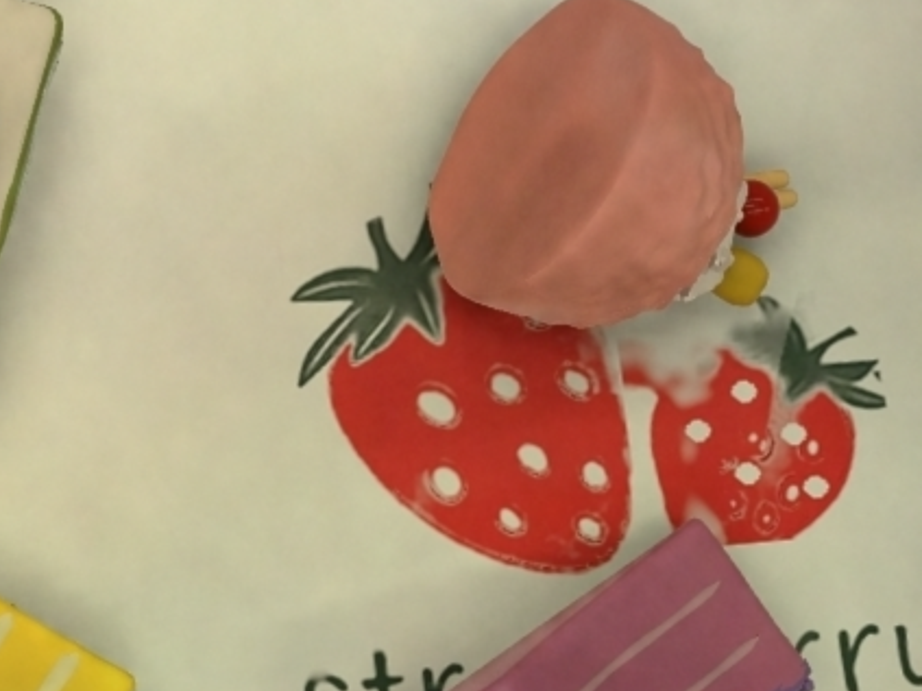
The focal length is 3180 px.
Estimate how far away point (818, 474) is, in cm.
54.6
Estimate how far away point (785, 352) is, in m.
0.55
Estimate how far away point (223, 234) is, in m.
0.55
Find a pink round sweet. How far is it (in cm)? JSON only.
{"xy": [646, 212], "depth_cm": 50.1}
